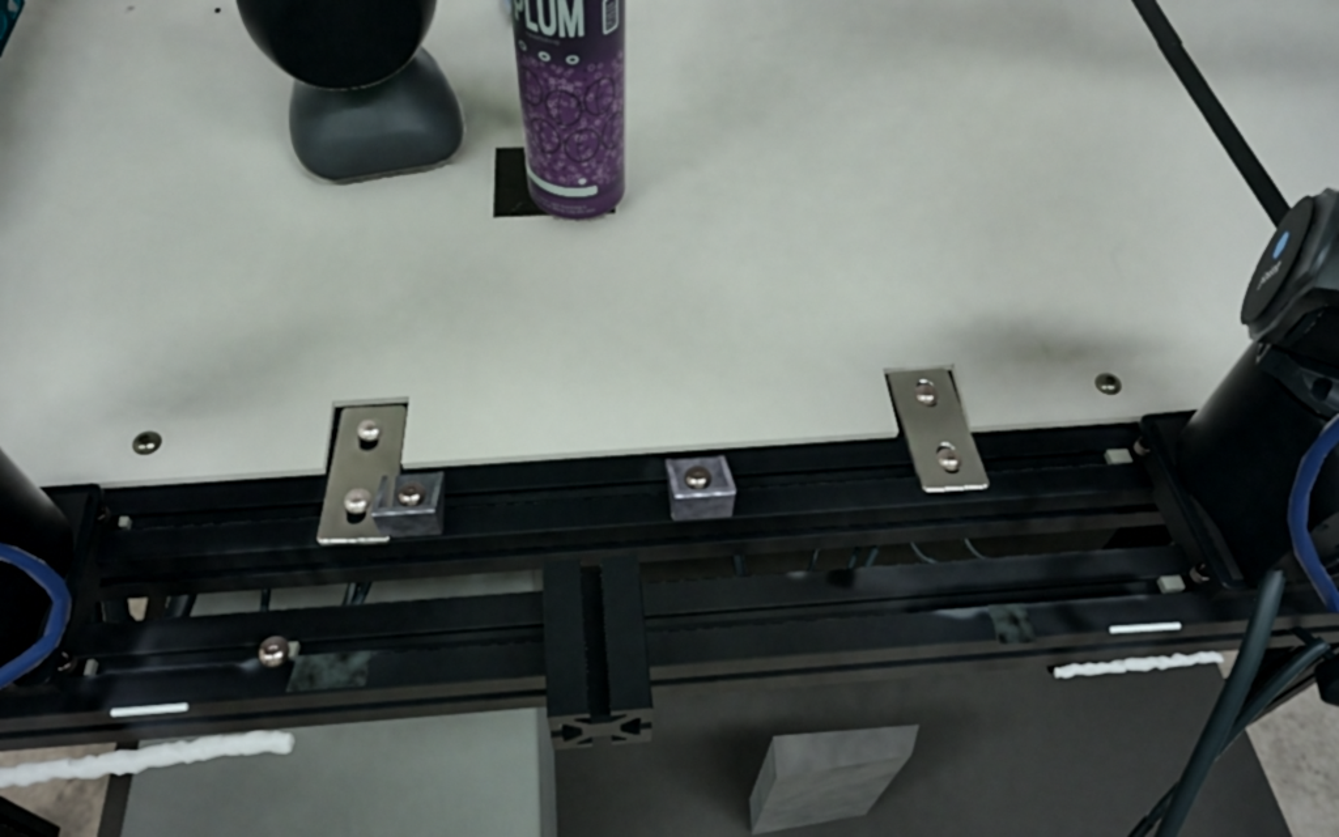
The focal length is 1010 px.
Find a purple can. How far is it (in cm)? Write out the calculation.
Location: (593, 88)
Edge pixels: (520, 109), (626, 109)
Size in pixels = 626 − 520 = 106 px
Real size ≈ 5.6 cm
Distance from the camera = focal length × real size ÷ size in pixels = 1010 × 5.6 ÷ 106 = 53.4 cm
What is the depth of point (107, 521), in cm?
46.5
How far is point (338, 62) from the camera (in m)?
0.52
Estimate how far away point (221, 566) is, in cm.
46.5
